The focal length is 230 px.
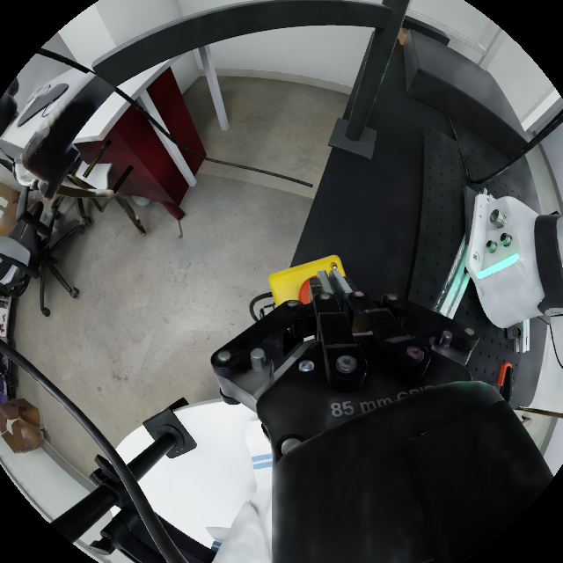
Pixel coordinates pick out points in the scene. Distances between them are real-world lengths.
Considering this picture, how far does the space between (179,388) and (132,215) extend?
885 millimetres

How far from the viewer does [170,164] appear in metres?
0.925

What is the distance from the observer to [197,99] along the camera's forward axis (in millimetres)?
1331

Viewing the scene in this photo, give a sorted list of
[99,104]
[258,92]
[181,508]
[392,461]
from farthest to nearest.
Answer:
[258,92] > [181,508] > [99,104] > [392,461]

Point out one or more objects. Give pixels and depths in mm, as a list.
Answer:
- desk chair (30, 257): 698 mm

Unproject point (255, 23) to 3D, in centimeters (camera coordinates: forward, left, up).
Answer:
(10.1, 2.1, 20.8)

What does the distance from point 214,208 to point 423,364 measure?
4.034 ft

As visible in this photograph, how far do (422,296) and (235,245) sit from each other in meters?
0.957

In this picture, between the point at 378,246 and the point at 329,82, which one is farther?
the point at 329,82

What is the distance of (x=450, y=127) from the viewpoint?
1.153ft

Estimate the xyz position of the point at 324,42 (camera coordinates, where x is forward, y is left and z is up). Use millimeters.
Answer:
(937, -287, 1604)

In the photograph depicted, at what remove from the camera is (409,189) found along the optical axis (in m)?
0.313

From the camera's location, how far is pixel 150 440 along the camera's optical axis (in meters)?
0.310

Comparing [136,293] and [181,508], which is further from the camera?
[136,293]

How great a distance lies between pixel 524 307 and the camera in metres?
0.174

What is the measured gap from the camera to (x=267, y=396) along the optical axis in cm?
6.9

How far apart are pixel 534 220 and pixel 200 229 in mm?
1237

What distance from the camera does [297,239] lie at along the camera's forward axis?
111.3 centimetres
